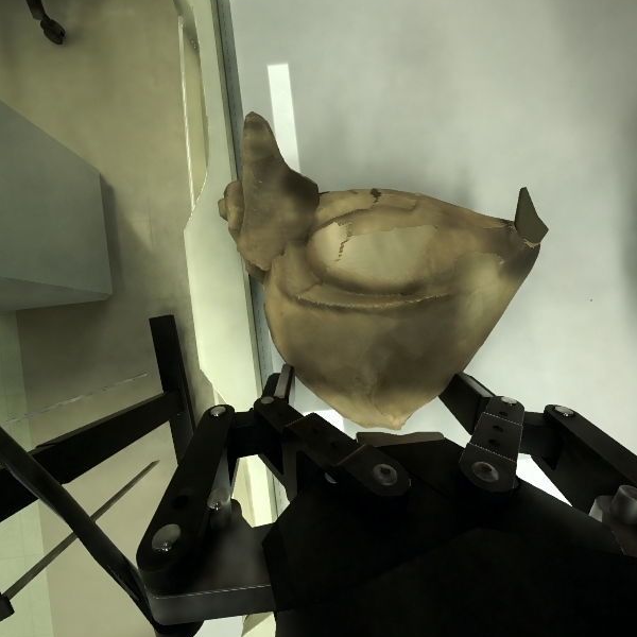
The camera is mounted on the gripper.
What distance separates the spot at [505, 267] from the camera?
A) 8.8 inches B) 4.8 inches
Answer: B
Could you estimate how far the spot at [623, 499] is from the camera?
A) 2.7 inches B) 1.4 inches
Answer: A
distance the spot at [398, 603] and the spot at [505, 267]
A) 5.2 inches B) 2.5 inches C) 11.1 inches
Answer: A
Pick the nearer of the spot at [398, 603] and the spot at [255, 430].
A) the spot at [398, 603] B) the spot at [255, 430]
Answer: A
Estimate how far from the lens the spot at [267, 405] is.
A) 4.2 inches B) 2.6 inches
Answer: A
